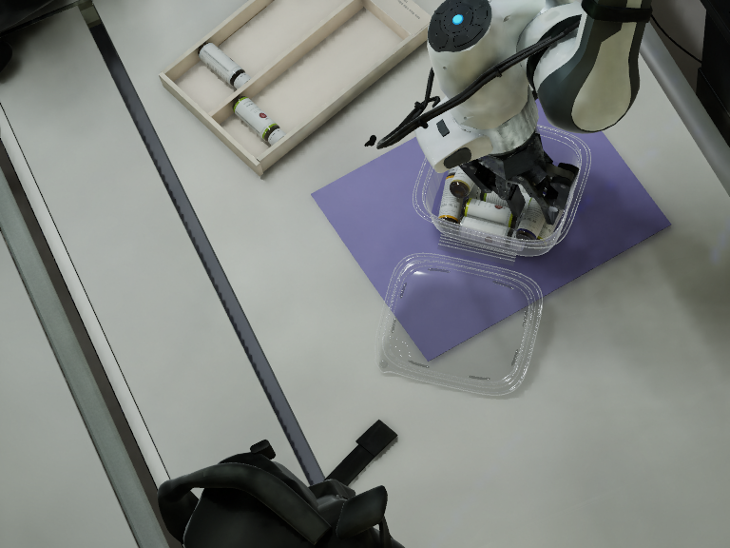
The spot at pixel (409, 458) is farther from the camera than the black bag at (323, 518) by 1.3 ft.
The camera sees the spot at pixel (645, 133) at a depth of 9.0 ft.
The photo places the bottle at (218, 64) at a depth of 9.2 ft.
